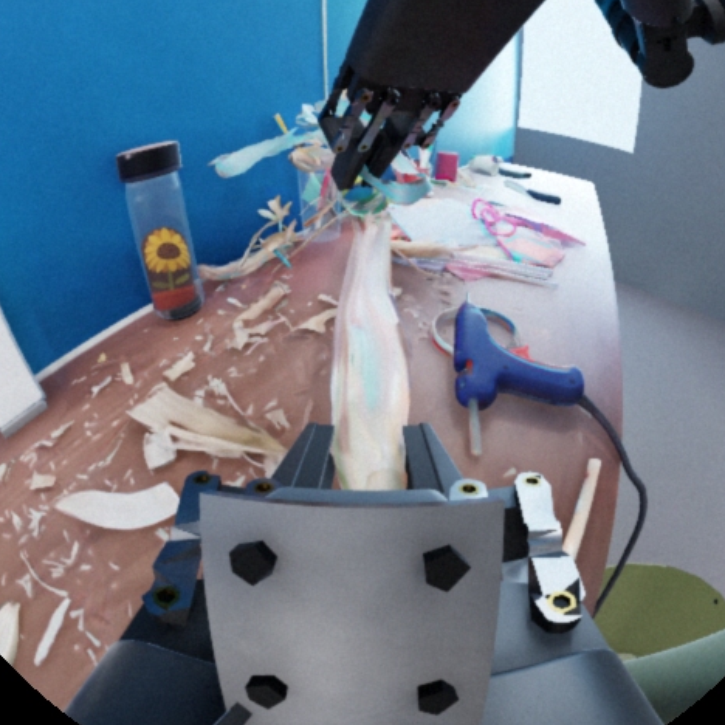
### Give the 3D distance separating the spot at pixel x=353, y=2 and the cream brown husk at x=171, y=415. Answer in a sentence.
A straight line from the spot at pixel x=353, y=2 to the cream brown husk at x=171, y=415 would be 29.1 in long.

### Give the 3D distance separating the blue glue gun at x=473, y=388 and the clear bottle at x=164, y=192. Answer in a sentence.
A straight line from the blue glue gun at x=473, y=388 to the clear bottle at x=164, y=192 would be 12.9 in long.

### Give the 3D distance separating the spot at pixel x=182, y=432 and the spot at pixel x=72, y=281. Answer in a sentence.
A straight line from the spot at pixel x=182, y=432 to the spot at pixel x=72, y=281 would be 9.2 in long.

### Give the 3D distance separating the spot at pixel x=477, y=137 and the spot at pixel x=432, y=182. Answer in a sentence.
A straight line from the spot at pixel x=477, y=137 to the spot at pixel x=432, y=182 would be 24.6 in long.

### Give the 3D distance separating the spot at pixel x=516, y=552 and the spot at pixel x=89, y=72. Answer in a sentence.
A straight line from the spot at pixel x=516, y=552 to the spot at pixel x=89, y=72 would be 19.0 in long.

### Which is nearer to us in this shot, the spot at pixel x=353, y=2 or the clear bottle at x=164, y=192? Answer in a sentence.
Measured from the camera, the closer of the spot at pixel x=353, y=2 and the clear bottle at x=164, y=192 is the clear bottle at x=164, y=192.

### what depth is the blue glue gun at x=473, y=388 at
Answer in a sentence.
The camera is separated from the blue glue gun at x=473, y=388 by 9.9 in.

